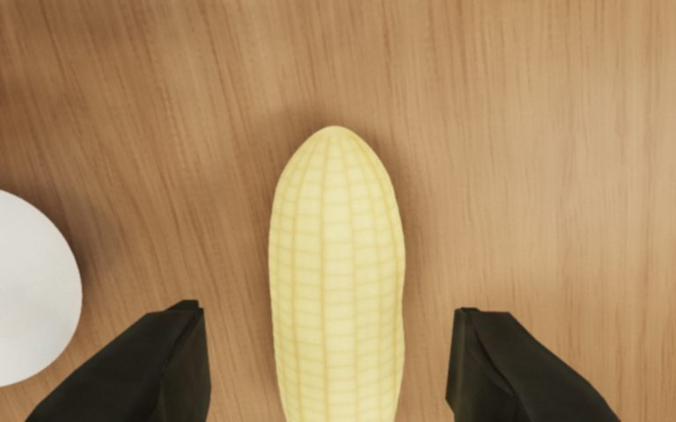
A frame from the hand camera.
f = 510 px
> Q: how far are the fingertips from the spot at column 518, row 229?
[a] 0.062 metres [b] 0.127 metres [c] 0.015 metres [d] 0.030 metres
[a] 0.062 metres
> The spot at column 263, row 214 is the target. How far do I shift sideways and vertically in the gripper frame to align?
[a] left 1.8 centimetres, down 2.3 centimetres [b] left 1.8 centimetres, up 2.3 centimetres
[b] left 1.8 centimetres, up 2.3 centimetres
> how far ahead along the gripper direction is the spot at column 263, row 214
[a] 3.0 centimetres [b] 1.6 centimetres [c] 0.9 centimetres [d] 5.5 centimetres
[a] 3.0 centimetres
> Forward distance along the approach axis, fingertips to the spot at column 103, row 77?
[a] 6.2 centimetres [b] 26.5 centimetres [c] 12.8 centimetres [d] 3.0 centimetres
[d] 3.0 centimetres
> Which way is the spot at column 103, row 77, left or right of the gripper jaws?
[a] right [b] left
[b] left
